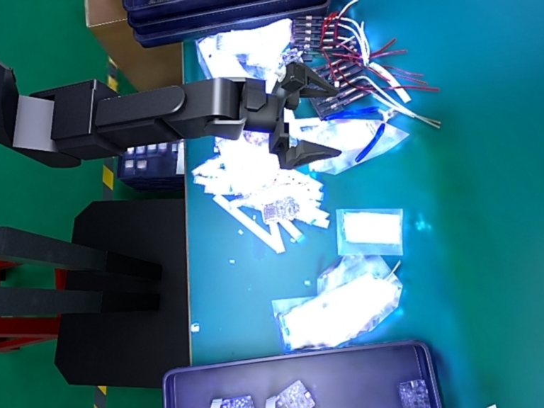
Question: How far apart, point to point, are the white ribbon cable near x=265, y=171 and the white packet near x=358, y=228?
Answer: Roughly 18.3cm.

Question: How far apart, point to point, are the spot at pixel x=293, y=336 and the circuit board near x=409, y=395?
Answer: Roughly 17.9cm.

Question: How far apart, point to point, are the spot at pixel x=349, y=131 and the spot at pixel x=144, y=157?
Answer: Roughly 98.3cm.

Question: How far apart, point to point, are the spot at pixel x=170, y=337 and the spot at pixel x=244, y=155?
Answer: Roughly 75.9cm.

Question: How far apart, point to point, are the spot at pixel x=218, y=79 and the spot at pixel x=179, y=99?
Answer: Roughly 6.0cm.

